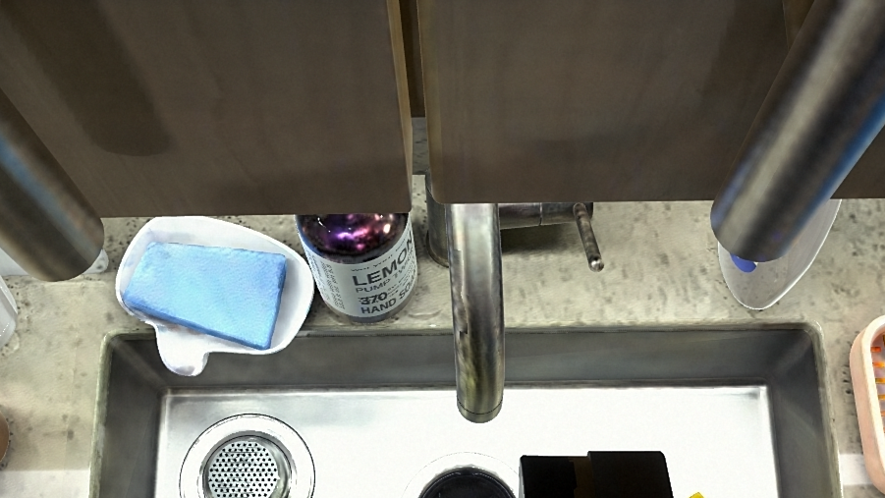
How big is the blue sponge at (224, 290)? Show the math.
True span ≈ 10.7 cm
Opposite edges: (135, 269), (279, 304)
Apparent span = √((279 - 135)² + (304 - 269)²) = 148 px
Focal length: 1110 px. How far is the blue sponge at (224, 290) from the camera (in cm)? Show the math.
Depth = focal length · true span / apparent span = 1110 · 10.7 / 148 = 80.2 cm
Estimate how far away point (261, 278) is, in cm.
79.7
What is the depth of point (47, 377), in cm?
81.0
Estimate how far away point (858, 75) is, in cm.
10.1
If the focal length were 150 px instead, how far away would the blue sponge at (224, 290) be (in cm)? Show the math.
Depth = focal length · true span / apparent span = 150 · 10.7 / 148 = 10.8 cm
